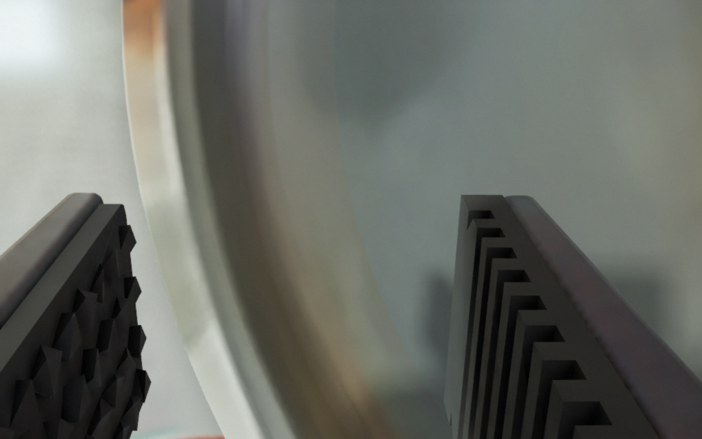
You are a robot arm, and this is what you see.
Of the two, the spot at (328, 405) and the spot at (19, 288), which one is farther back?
spot at (328, 405)

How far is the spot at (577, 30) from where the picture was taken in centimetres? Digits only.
21.7

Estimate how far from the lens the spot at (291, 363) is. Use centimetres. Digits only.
21.3

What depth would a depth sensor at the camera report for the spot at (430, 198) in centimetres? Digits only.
22.0

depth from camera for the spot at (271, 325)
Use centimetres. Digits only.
21.0

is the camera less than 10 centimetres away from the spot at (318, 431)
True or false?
false

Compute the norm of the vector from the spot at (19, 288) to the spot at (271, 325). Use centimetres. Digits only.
16.2

